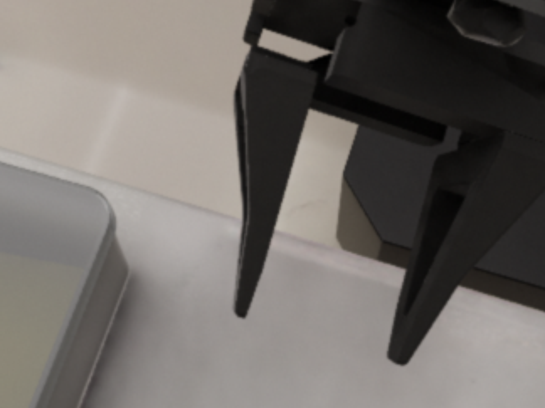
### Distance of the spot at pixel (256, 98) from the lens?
23.8 centimeters.

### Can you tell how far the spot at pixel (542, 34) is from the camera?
98.9 centimeters.

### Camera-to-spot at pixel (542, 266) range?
88.7 centimeters.

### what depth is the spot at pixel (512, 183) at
24.4 centimeters.

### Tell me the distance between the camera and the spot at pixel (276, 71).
23.5 centimeters.

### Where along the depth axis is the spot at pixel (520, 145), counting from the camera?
24.1 centimeters.

